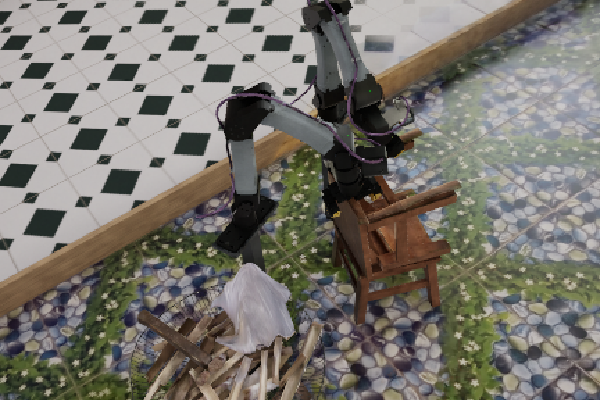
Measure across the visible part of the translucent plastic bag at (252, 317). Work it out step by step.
Real size ≈ 21.6 cm
Opposite edges: (231, 348), (277, 282)
Apparent size = √((277 − 231)² + (348 − 282)²) = 80 px
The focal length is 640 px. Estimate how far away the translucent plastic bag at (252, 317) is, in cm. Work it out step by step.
Distance from the camera = focal length × real size ÷ apparent size = 640 × 21.6 ÷ 80 = 172.8 cm
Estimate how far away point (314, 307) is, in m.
2.07
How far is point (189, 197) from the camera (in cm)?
239.6
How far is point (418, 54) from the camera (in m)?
2.64
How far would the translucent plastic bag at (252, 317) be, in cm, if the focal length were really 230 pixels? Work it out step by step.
Distance from the camera = focal length × real size ÷ apparent size = 230 × 21.6 ÷ 80 = 62.1 cm
